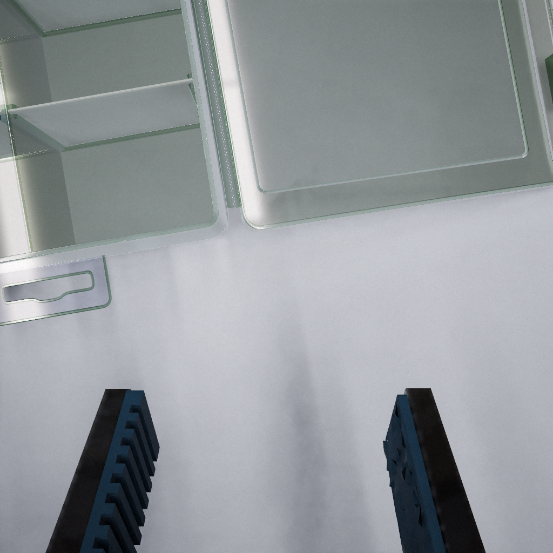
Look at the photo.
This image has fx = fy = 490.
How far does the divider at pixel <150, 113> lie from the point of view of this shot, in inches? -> 7.2in
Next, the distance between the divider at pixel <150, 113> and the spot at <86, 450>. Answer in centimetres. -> 12.7cm
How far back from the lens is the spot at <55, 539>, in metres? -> 0.087m
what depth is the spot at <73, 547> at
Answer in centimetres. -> 8.6cm
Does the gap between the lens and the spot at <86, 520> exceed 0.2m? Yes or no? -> no
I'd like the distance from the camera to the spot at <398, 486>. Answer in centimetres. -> 11.0cm
